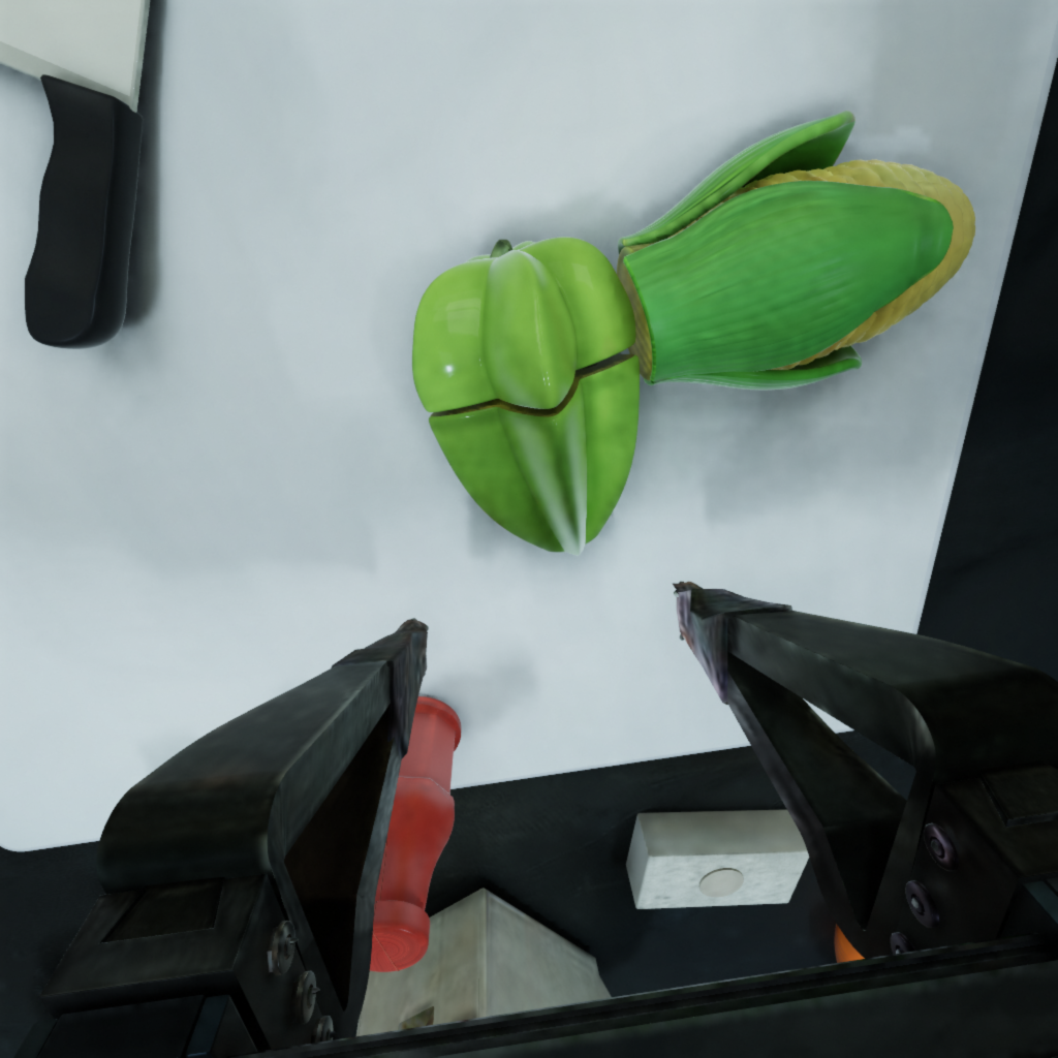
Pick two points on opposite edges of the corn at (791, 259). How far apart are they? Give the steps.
Actual size ≈ 3.4 cm
Edges: (774, 183), (814, 355)
Apparent size = √((814 − 774)² + (355 − 183)²) = 177 px
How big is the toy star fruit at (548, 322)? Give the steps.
Actual size ≈ 4.8 cm
Edges: (414, 326), (635, 320)
Apparent size = √((635 − 414)² + (326 − 320)²) = 221 px
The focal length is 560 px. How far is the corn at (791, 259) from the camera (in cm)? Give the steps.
Depth = focal length × actual size ÷ apparent size = 560 × 3.4 ÷ 177 = 10.8 cm
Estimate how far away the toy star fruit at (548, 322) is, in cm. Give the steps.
Depth = focal length × actual size ÷ apparent size = 560 × 4.8 ÷ 221 = 12.2 cm
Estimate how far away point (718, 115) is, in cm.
13.0
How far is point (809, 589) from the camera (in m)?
0.193
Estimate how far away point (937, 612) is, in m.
0.210
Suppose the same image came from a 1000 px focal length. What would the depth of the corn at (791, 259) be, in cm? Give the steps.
Depth = focal length × actual size ÷ apparent size = 1000 × 3.4 ÷ 177 = 19.2 cm
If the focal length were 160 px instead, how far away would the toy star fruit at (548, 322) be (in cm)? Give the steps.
Depth = focal length × actual size ÷ apparent size = 160 × 4.8 ÷ 221 = 3.5 cm
